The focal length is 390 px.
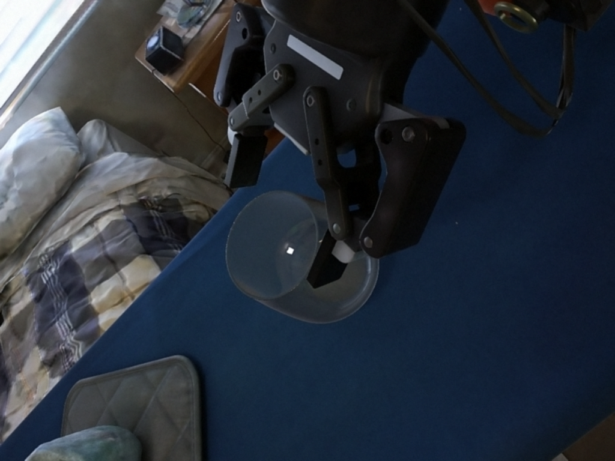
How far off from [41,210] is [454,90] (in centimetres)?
109.6

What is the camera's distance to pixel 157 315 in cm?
43.2

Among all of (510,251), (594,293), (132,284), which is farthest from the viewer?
(132,284)

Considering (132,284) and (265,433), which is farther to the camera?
(132,284)

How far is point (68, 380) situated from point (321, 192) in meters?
0.39

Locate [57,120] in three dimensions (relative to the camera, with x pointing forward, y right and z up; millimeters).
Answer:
(1221, -778, 343)

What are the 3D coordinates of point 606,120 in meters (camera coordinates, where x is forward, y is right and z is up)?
(0.265, 0.203, 0.075)

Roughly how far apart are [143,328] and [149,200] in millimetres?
645

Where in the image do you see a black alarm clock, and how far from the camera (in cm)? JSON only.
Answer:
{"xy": [160, 50], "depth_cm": 107.9}

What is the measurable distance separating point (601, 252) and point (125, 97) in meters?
1.65

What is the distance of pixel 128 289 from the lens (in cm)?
81.8

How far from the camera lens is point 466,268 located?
281 mm

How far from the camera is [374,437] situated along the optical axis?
0.911 ft

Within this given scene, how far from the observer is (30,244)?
42.56 inches

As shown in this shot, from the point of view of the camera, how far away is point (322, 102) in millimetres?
166

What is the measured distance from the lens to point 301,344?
0.33 metres

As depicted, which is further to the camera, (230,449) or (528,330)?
(230,449)

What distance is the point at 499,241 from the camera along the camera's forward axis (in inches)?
10.86
